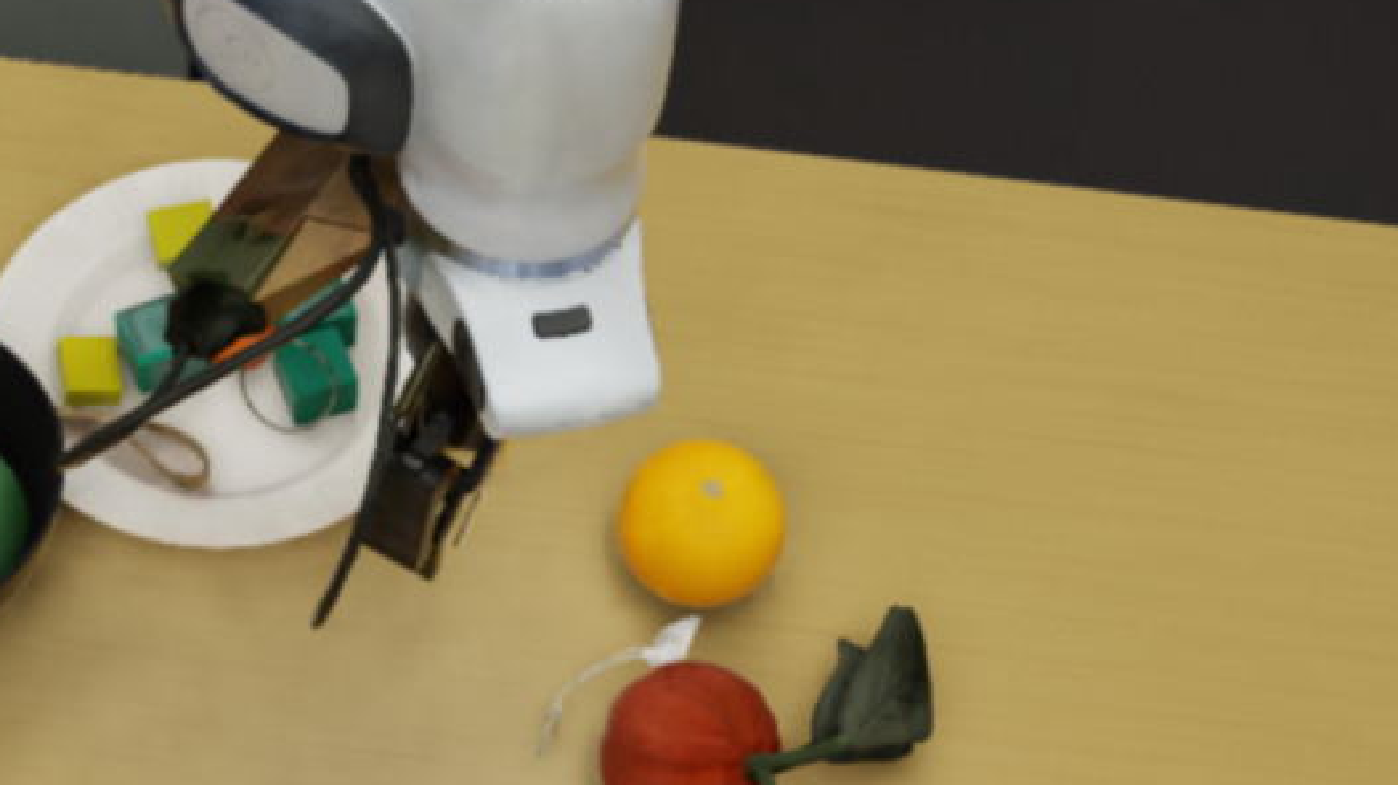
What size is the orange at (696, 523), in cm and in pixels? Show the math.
True size ≈ 7.6 cm
Endpoints: (618, 523), (787, 523)
Size in the image = 787 - 618 = 169 px
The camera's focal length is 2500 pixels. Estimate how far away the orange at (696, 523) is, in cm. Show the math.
Distance from the camera = focal length · true size / size in the image = 2500 · 7.6 / 169 = 112.4 cm
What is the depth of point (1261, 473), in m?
1.21
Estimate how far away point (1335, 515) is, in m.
1.20
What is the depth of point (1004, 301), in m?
1.25
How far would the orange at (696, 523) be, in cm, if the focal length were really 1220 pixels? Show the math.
Distance from the camera = focal length · true size / size in the image = 1220 · 7.6 / 169 = 54.9 cm
